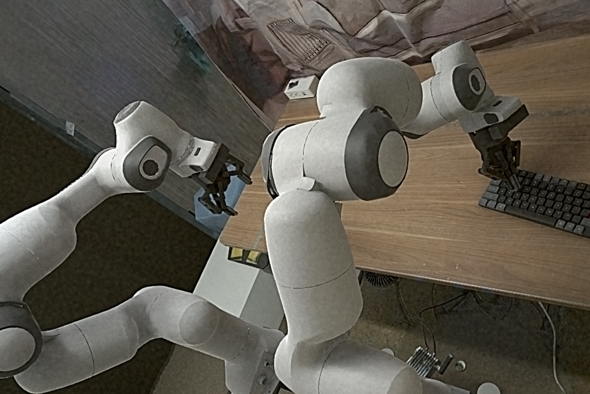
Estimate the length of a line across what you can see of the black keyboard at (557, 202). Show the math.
Physical span ≈ 11.7 cm
Edges: (550, 227), (564, 178)
Span in the image = √((564 − 550)² + (227 − 178)²) = 51 px
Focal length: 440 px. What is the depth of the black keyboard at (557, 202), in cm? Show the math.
Depth = focal length × physical span ÷ span in the image = 440 × 11.7 ÷ 51 = 100.9 cm
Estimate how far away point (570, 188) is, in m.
0.953
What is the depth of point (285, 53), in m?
1.622
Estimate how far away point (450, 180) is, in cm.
117.0
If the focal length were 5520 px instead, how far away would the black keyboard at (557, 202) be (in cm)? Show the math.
Depth = focal length × physical span ÷ span in the image = 5520 × 11.7 ÷ 51 = 1266.4 cm
